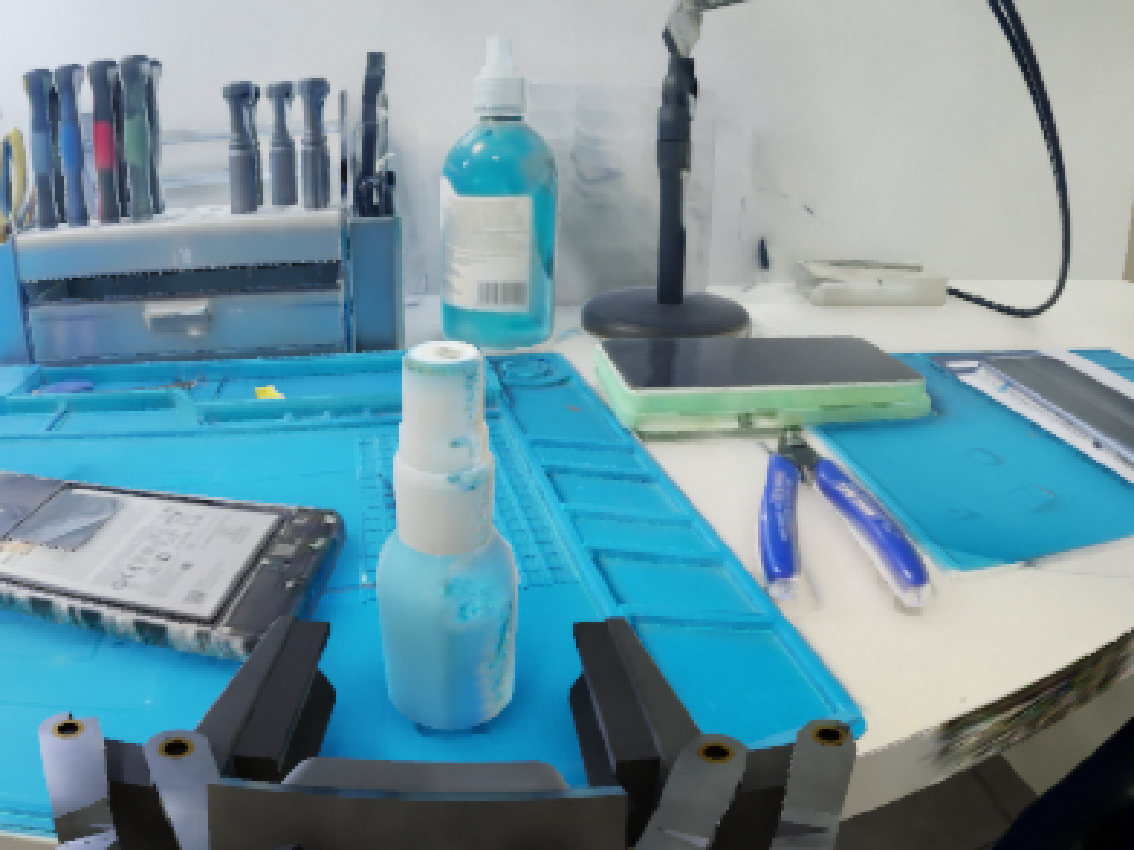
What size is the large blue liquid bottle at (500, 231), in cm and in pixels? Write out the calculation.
Real size ≈ 14.0 cm
Edges: (500, 115), (500, 349)
Size in pixels = 349 - 115 = 234 px
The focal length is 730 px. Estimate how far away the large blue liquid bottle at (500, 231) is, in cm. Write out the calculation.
Distance from the camera = focal length · real size / size in pixels = 730 · 14.0 / 234 = 43.7 cm
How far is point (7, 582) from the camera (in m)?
0.192
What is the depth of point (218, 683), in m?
0.171
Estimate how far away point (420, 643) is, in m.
0.148
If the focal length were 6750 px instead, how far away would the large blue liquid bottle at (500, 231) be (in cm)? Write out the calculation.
Distance from the camera = focal length · real size / size in pixels = 6750 · 14.0 / 234 = 403.8 cm
